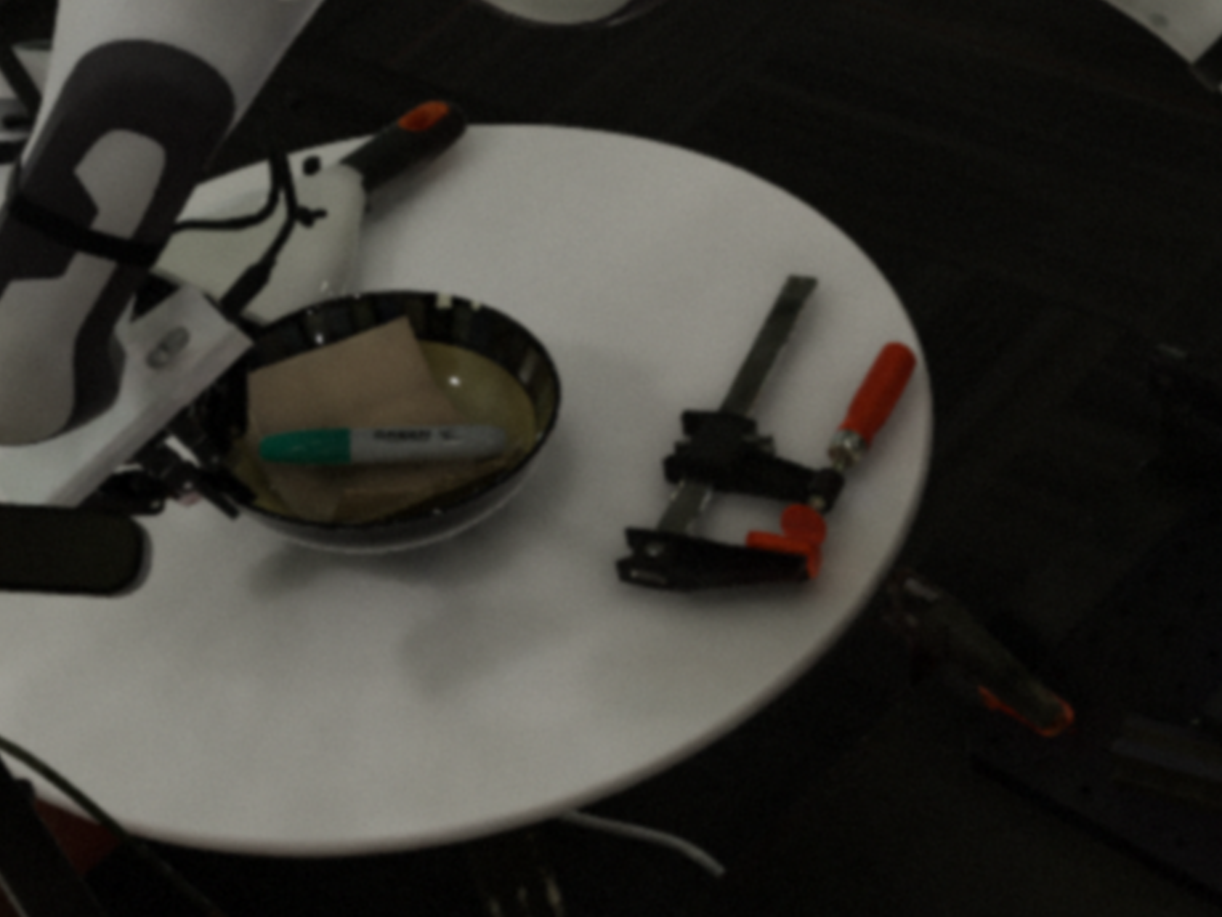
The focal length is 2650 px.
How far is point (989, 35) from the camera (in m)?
3.070
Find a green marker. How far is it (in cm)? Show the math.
Location: (471, 447)
Edge pixels: (351, 443), (506, 443)
Size in pixels = 506 - 351 = 155 px
Physical size ≈ 8.5 cm
Depth = focal length · physical size / size in pixels = 2650 · 8.5 / 155 = 145.3 cm
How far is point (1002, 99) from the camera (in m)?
2.975
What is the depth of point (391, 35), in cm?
318.8
